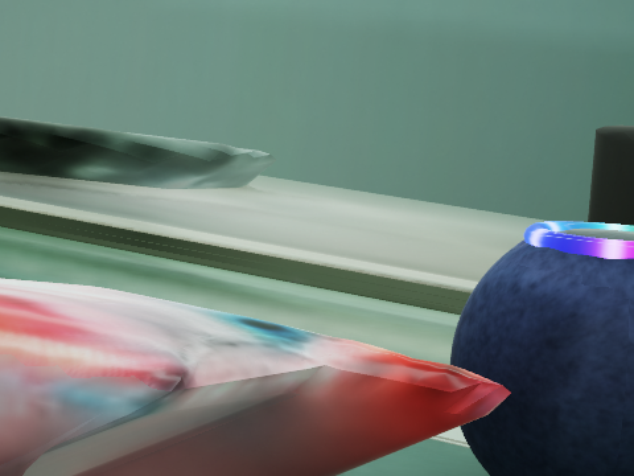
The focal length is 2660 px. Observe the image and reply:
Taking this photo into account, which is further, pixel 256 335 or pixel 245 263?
pixel 245 263

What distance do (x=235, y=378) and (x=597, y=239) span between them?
211 millimetres

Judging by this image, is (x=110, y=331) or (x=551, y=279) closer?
(x=110, y=331)

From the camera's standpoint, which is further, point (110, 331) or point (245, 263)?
point (245, 263)

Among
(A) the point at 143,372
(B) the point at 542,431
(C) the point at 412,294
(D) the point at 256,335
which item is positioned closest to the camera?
(A) the point at 143,372

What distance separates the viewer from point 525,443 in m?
1.085

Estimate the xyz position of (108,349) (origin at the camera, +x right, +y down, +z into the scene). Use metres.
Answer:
(-0.074, 0.040, 0.948)

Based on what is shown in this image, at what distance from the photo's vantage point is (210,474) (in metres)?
1.040

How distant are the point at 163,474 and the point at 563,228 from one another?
0.713 ft

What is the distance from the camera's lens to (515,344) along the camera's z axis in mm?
1083

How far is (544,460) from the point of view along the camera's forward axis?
3.556 ft

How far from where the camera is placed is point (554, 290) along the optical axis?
1.083 metres

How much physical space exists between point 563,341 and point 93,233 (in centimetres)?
111.4

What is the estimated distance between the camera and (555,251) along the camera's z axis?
3.602ft

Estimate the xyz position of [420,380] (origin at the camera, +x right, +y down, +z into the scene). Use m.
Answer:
(0.038, 0.052, 0.977)

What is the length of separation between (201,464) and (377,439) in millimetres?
80

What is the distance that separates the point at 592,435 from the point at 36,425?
0.808ft

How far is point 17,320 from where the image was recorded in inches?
38.74

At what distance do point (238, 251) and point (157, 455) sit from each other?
3.290 ft

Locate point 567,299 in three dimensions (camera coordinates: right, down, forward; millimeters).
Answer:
(102, 25, 1079)

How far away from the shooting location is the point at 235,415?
101.0cm

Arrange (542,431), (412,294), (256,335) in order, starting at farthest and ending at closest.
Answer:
(412,294), (542,431), (256,335)

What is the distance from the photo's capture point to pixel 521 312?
108.6 centimetres
